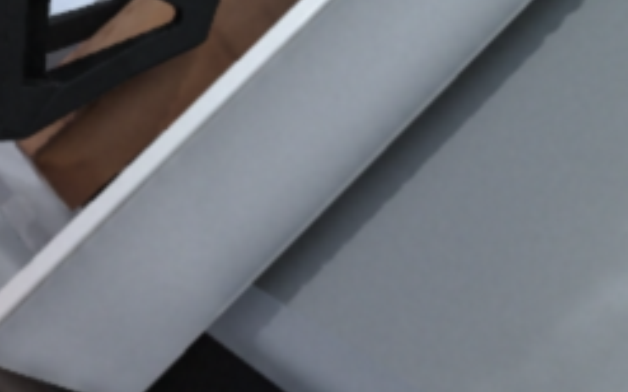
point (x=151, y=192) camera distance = 23.2 centimeters
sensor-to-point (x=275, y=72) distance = 24.1 centimeters
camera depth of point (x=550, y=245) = 24.3 centimeters
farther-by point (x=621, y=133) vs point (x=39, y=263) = 4.2 centimeters
